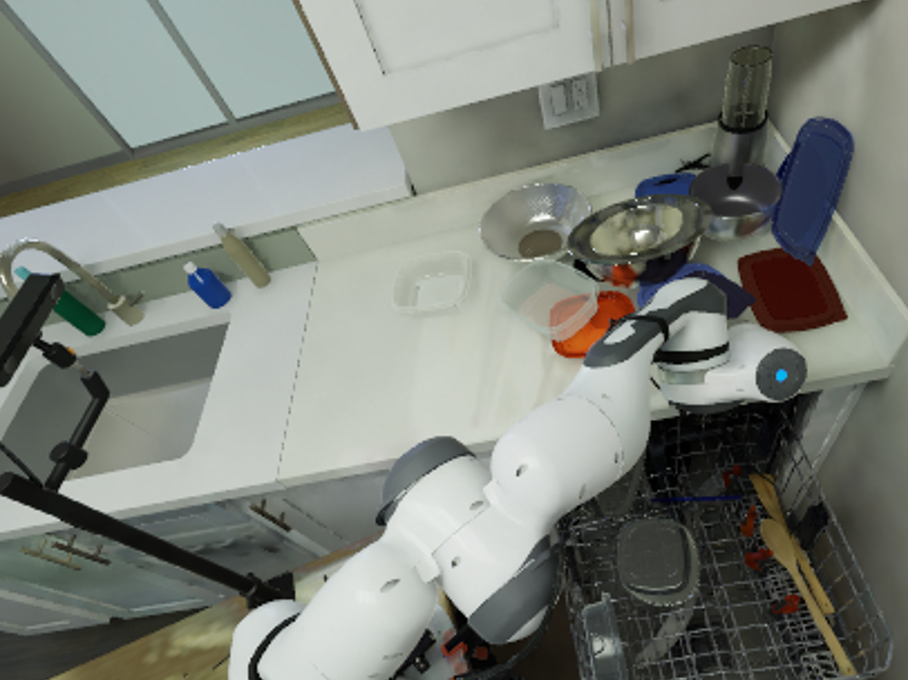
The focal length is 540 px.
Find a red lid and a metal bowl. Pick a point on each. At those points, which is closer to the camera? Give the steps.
Red lid: at (806, 287), depth ≈ 102.8 cm
Metal bowl: at (537, 209), depth ≈ 131.5 cm
Compare the depths: 102.8 < 131.5
Closer to the camera: red lid
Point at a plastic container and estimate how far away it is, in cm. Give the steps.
Pixel: (669, 560)
Edge pixels: (658, 519), (658, 605)
Apparent span = 605 − 519 = 86 px
Physical span ≈ 16.7 cm
Depth = focal length × physical span / apparent span = 540 × 16.7 / 86 = 104.9 cm
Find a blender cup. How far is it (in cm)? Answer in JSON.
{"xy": [752, 61], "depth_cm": 101.9}
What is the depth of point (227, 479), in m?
1.086
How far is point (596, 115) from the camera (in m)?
1.197
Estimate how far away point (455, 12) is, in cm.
72.9
